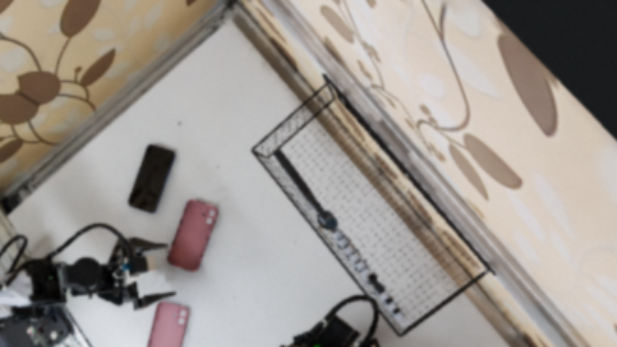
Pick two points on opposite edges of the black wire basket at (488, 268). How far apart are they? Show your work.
True size: about 16.3 cm
Opposite edges: (327, 244), (411, 172)
Size in pixels = sqrt((411 - 327)^2 + (244 - 172)^2) = 111 px
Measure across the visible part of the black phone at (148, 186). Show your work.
True size: about 14.6 cm
Opposite edges: (140, 210), (162, 147)
Size in pixels = sqrt((162 - 140)^2 + (210 - 147)^2) = 67 px
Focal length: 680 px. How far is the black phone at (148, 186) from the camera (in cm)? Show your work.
Distance = focal length * true size / size in pixels = 680 * 14.6 / 67 = 148.2 cm
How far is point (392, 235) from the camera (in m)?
1.37
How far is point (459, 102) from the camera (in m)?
0.66
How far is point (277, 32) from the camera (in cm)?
138.0
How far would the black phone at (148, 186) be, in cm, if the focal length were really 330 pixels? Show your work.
Distance = focal length * true size / size in pixels = 330 * 14.6 / 67 = 71.9 cm
